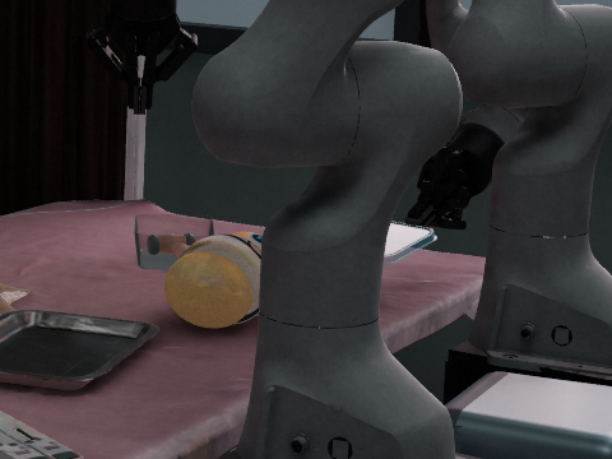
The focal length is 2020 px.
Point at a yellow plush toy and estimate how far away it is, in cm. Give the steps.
Position in the image: (230, 282)
Endpoints: (213, 234), (213, 327)
Apparent span = 327 - 234 = 93 px
True span ~ 11.1 cm
Depth = focal length * true span / apparent span = 2020 * 11.1 / 93 = 241.1 cm
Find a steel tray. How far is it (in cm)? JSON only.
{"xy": [45, 343], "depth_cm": 226.2}
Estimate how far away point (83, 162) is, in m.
3.165
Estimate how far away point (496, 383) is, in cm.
207.7
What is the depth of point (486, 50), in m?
2.135
